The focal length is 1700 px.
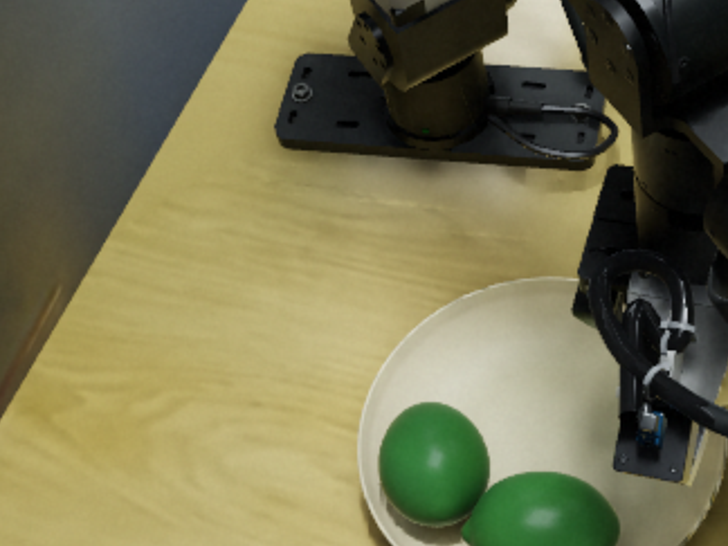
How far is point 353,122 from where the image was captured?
1.046 meters

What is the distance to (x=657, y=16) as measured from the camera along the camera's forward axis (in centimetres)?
57.4

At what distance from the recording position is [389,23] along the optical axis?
89.8 centimetres

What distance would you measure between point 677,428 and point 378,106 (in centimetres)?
41.7

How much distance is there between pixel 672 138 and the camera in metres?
0.637

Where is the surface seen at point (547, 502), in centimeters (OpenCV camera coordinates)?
(8.9, 11.2, 82.2)

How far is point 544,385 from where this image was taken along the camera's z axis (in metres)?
0.927

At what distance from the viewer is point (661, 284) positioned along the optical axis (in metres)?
0.717

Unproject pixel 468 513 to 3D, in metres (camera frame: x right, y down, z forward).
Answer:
(0.053, 0.122, 0.862)

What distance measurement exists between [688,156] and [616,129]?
0.348 m

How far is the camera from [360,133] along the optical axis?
3.407ft

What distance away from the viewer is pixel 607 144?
38.52 inches
